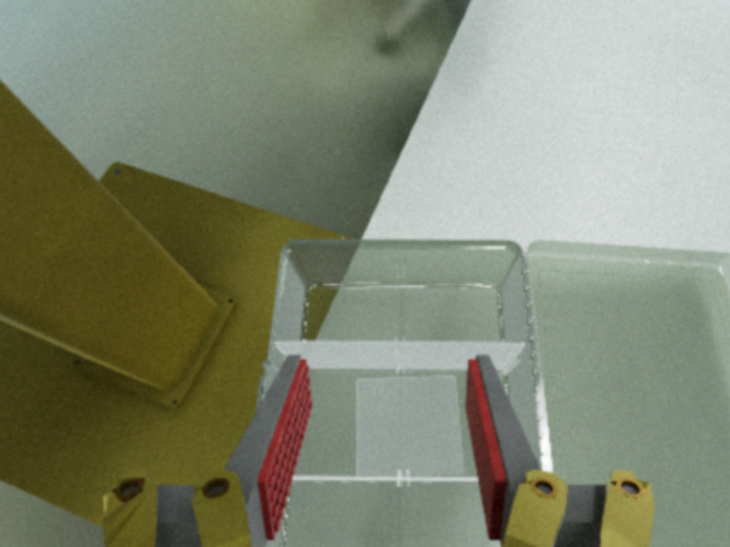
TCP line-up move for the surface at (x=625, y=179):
Right 6 in / up 2 in
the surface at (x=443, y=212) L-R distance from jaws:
Right 1 in
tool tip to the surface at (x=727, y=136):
12 in
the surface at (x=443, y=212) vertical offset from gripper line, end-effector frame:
Up 1 in
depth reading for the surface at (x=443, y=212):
12 in
